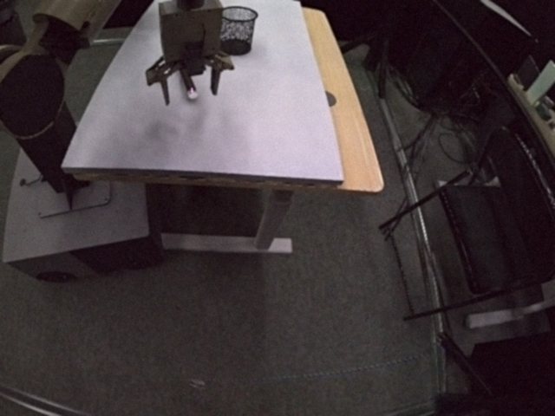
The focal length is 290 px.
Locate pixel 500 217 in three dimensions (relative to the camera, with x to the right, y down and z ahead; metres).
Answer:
(0.840, 0.034, 0.844)

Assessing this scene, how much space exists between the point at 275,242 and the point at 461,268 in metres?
0.953

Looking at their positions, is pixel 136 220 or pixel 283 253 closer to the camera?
pixel 136 220

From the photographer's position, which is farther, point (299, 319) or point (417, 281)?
point (417, 281)

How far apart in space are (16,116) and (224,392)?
941 mm

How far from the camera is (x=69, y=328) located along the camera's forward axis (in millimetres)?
772

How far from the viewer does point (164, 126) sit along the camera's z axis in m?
0.464

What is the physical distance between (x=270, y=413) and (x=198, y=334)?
0.370 m

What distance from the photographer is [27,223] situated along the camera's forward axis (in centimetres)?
62.6

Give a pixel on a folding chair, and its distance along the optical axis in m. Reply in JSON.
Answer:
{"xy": [517, 238], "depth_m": 0.813}

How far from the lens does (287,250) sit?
1.058 meters

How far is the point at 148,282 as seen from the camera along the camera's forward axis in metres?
0.921

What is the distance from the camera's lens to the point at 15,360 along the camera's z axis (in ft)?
2.097

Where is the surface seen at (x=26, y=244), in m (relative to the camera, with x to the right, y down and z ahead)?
(-0.731, 0.107, 0.598)

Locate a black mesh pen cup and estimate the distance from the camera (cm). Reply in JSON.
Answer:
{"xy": [233, 49], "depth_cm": 58.3}

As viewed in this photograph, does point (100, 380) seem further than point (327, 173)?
Yes

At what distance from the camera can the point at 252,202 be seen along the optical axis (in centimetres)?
115.0

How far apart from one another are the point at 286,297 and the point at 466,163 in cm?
146.5

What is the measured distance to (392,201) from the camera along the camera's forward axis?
4.244 ft
